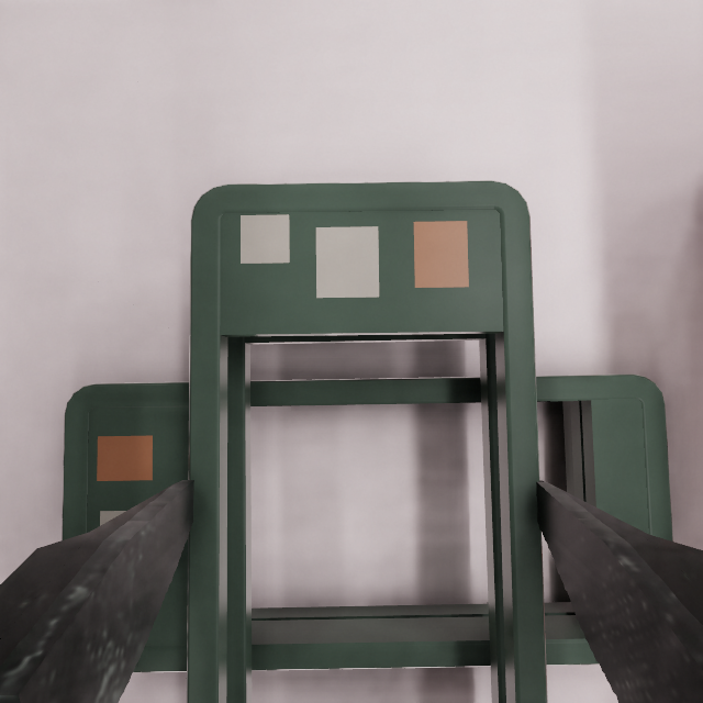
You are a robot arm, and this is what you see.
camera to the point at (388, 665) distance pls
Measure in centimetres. It's about 13 cm away.
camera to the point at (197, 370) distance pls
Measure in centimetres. It's about 11 cm away.
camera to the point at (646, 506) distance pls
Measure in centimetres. It's about 13 cm away.
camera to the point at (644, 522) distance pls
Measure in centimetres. It's about 13 cm away.
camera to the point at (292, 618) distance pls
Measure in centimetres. It's about 15 cm away.
